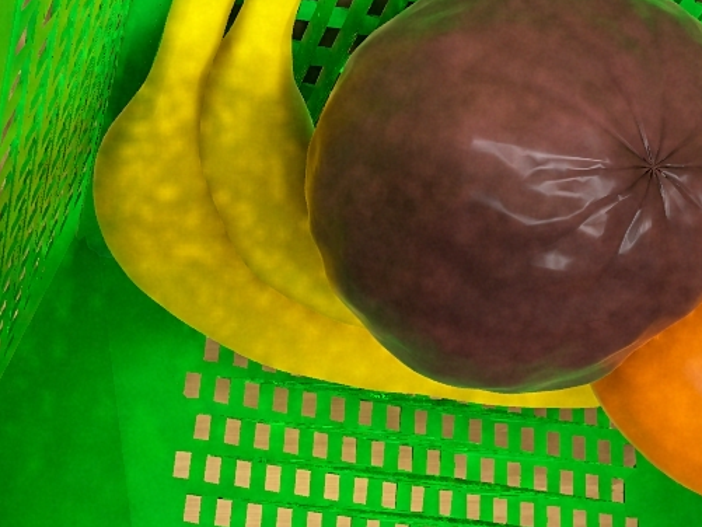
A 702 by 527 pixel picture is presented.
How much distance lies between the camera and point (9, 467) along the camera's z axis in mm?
255

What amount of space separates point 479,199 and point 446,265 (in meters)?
0.01

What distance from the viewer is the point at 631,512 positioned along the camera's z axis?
0.32m

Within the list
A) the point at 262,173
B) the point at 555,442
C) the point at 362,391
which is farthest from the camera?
the point at 555,442

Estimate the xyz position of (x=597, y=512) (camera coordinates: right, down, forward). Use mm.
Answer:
(67, 68, 314)

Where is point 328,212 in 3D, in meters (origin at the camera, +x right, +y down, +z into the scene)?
(-0.004, -0.009, 0.203)

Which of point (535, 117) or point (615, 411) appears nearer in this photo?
point (535, 117)

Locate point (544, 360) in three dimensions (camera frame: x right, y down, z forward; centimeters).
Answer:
(3.3, 1.6, 19.5)

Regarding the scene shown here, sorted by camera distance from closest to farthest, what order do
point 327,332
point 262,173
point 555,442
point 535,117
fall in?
point 535,117 < point 262,173 < point 327,332 < point 555,442

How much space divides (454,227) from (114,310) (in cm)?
13.5

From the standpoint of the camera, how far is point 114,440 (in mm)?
279

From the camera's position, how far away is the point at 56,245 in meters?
0.26

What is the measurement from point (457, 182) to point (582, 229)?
0.02 m

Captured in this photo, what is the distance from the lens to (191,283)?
0.815 ft

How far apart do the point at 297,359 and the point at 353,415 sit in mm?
35

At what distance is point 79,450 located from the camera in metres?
0.27

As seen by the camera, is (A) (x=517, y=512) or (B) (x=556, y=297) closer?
(B) (x=556, y=297)

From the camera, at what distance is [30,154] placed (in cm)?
17.2

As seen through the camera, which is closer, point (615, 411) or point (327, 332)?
point (615, 411)

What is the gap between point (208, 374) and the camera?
0.960ft

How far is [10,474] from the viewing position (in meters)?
0.26

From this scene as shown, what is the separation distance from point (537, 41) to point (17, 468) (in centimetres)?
15.5

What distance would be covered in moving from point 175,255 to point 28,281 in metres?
0.03
